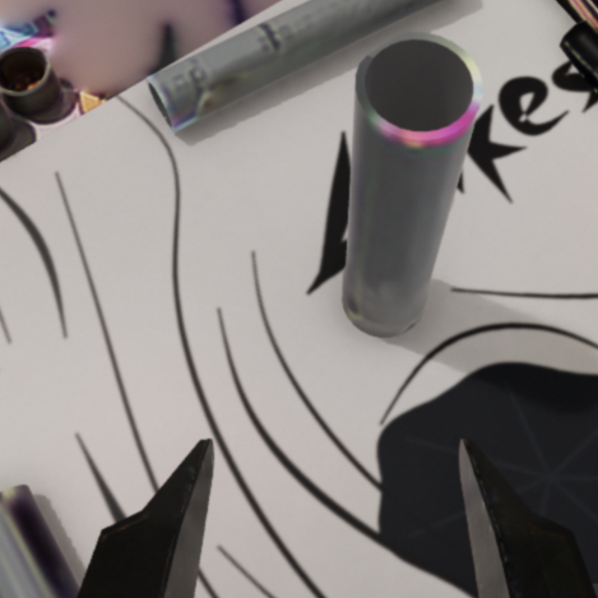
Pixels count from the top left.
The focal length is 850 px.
Query: Which is the far one, pixel (379, 292) or the black wrapped rod at (582, 45)?
Result: black wrapped rod at (582, 45)
Query: Which is the far one, pixel (565, 19) or pixel (341, 435)?
Result: pixel (565, 19)
Query: How far from the camera would you say pixel (33, 222) is in cm? Number only.
Result: 29.2
